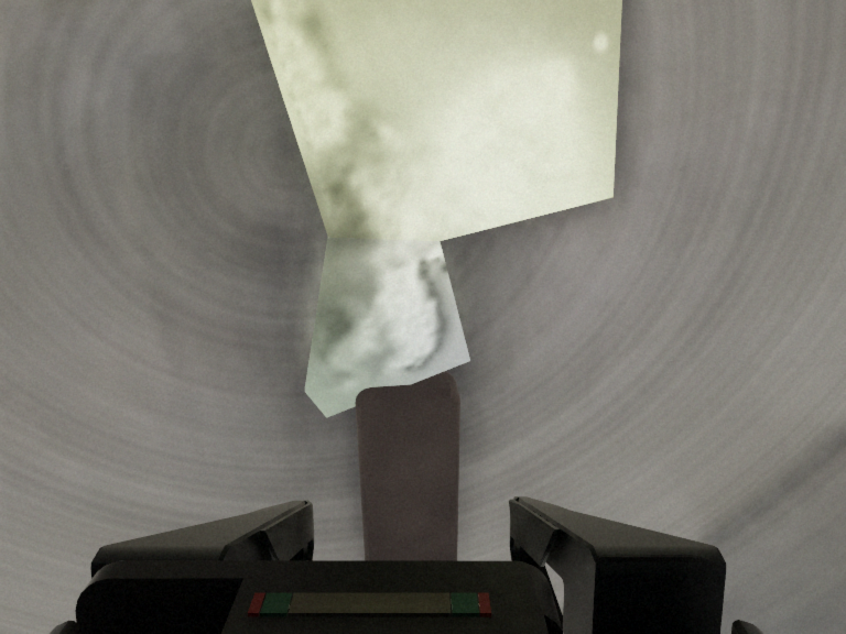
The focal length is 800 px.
How far do I shift left or right to line up with the spot at column 768, row 426? In mm, please.

98 millimetres to the right.

Along the gripper's axis, how far is the spot at column 737, row 613 ahead of the jaws? In mm, please.

22 millimetres.

Straight-line distance, gripper fingertips to the spot at column 534, row 478? In mm, please.

39 millimetres.

In the wrist cam, what up/down offset separates the end effector's pointing axis from the spot at column 768, row 426? In mm, please.

19 millimetres up.

What side-to-side motion aligns the claw with the spot at column 737, row 613? In mm, please.

94 millimetres to the right.

